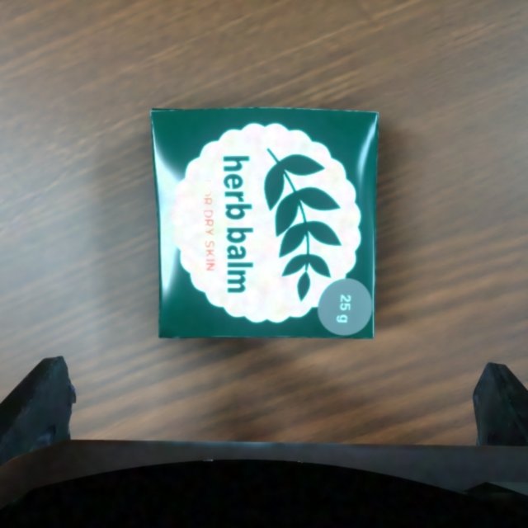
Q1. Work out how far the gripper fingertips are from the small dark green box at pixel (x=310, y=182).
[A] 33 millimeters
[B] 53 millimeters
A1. [B] 53 millimeters

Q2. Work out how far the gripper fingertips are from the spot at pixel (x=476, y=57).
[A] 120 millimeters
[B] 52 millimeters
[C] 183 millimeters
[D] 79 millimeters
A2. [A] 120 millimeters

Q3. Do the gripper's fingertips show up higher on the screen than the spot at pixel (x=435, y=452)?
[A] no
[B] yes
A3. [B] yes

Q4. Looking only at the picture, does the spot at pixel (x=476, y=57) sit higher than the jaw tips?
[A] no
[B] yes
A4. [B] yes

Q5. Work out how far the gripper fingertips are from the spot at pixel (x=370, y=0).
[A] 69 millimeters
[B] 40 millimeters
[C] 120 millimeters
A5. [C] 120 millimeters

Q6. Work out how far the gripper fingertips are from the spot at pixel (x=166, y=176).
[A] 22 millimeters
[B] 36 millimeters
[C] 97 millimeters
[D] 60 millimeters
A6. [D] 60 millimeters

